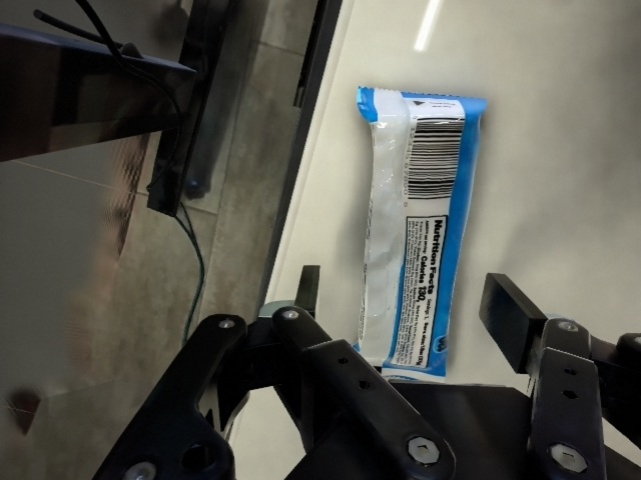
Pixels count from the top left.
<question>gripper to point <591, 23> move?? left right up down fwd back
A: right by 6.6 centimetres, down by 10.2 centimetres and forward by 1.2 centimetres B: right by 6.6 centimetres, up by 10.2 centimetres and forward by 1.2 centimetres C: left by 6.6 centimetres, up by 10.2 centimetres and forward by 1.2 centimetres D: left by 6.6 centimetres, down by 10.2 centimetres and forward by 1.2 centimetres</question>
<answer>B</answer>
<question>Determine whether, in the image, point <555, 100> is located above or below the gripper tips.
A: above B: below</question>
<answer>A</answer>
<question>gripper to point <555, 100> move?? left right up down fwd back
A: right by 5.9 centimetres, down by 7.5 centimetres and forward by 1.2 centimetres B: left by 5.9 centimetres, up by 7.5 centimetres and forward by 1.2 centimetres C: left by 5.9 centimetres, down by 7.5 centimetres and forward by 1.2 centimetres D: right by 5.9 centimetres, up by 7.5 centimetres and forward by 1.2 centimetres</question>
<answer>D</answer>
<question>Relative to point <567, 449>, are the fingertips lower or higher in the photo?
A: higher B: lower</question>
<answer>A</answer>
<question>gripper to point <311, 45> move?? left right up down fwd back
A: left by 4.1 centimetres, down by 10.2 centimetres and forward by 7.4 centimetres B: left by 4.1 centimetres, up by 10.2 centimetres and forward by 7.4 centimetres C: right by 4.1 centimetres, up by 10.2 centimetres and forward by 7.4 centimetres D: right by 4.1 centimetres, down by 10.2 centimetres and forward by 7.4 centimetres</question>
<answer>B</answer>
